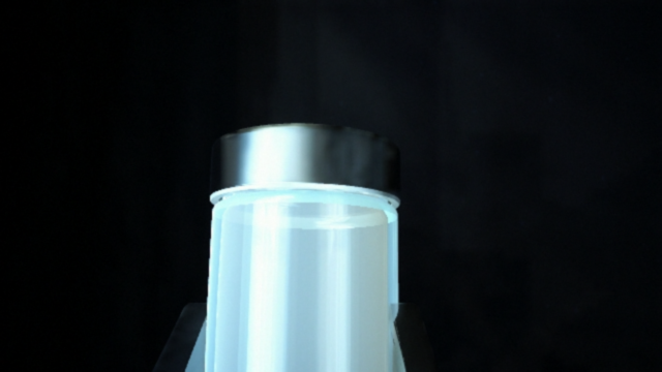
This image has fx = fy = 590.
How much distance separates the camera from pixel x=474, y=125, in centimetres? Looks like 22.0 cm.
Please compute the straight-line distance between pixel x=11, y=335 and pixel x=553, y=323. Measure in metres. It comes to 0.186 m.
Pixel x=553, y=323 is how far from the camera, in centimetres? Roughly 20.3 cm from the viewpoint.
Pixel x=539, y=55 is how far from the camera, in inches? I'd estimate 8.9 in.
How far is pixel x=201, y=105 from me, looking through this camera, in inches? I'd estimate 8.7 in.
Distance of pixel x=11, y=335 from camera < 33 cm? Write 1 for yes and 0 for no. 1
